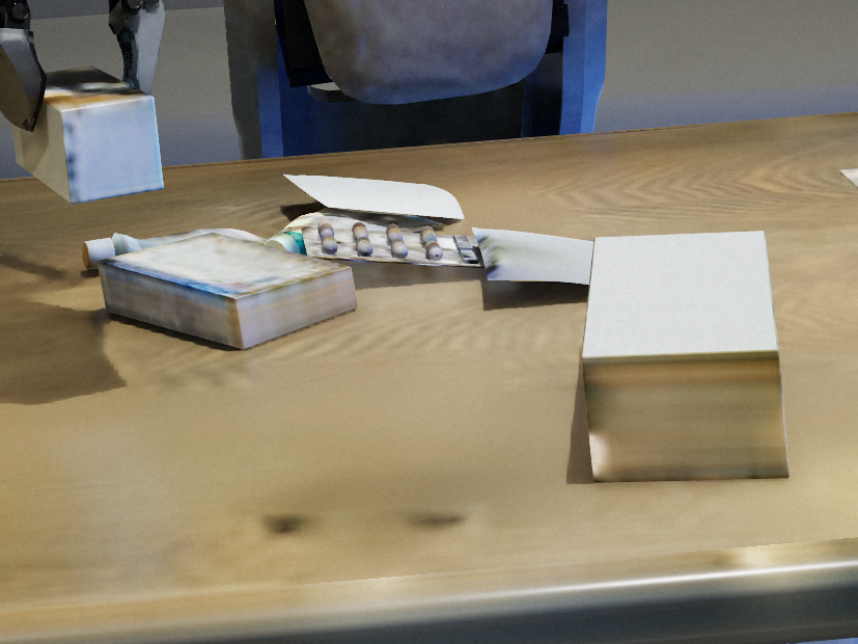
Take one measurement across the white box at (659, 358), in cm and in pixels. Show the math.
Real size ≈ 7.5 cm
Opposite edges: (582, 362), (779, 354)
Size in the image = √((779 − 582)² + (362 − 354)²) = 197 px
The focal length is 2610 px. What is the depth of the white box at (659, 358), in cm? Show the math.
Distance from the camera = focal length × real size / size in the image = 2610 × 7.5 / 197 = 99.4 cm
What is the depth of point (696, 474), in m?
1.01
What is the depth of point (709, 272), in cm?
109.4
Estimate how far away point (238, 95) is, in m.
1.66
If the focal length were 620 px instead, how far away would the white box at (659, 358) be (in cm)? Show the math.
Distance from the camera = focal length × real size / size in the image = 620 × 7.5 / 197 = 23.6 cm
